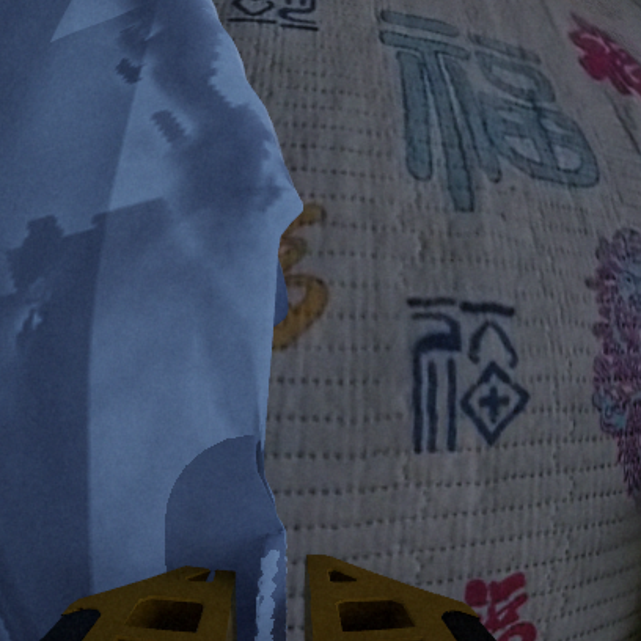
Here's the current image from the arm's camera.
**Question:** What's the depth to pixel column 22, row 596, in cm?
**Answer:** 7.2 cm

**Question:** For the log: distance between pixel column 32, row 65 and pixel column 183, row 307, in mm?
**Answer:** 133 mm

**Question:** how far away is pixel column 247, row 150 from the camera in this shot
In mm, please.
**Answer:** 99 mm

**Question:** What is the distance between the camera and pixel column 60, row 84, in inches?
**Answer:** 4.7 in

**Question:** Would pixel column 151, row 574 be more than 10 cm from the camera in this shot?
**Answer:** no

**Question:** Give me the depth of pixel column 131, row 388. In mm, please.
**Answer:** 82 mm

